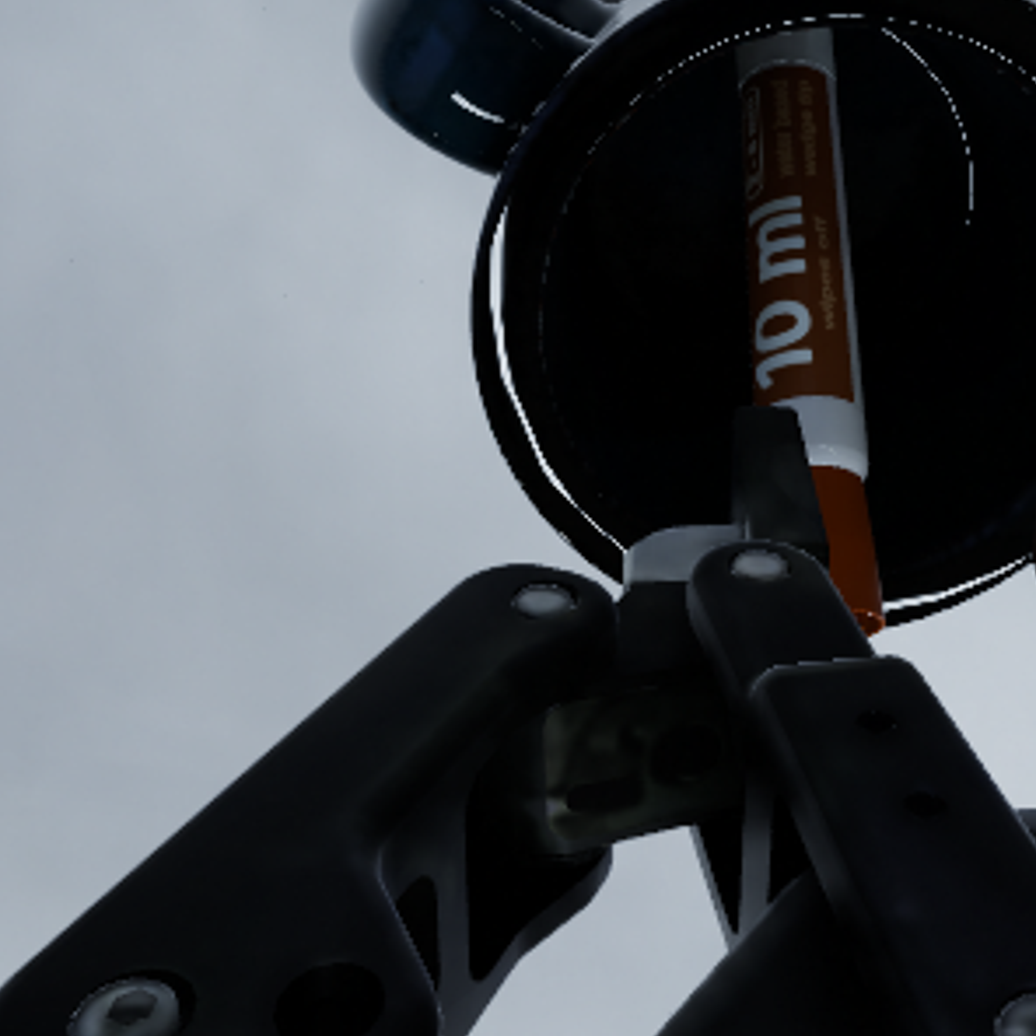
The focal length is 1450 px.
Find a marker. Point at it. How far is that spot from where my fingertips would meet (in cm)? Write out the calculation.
Where the fingertips would meet: pixel (914, 485), depth ≈ 17.3 cm
Marker: pixel (803, 204), depth ≈ 23.6 cm
Ahead = object depth − fingertip depth = 23.6 − 17.3 = 6.3 cm
Right of the fingertips ≈ -1.0 cm
Down from the fingertips ≈ -3.9 cm
Distance = √(ahead² + right² + down²) = √(6.3² + (-1.0)² + (-3.9)²) = 7.5 cm
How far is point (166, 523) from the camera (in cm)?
31.2
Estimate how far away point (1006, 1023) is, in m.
0.071
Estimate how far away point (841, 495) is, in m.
0.214
